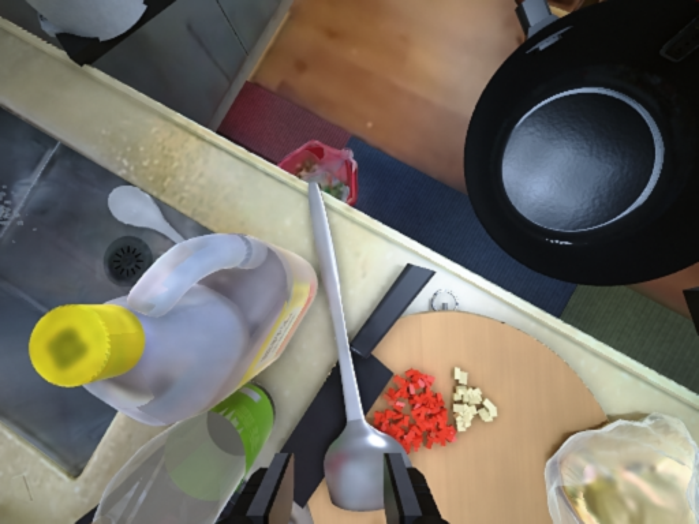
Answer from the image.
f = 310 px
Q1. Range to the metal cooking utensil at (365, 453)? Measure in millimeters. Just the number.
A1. 313

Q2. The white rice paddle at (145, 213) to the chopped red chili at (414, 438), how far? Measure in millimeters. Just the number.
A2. 657

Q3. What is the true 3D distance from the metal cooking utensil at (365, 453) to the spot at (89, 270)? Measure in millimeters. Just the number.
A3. 690

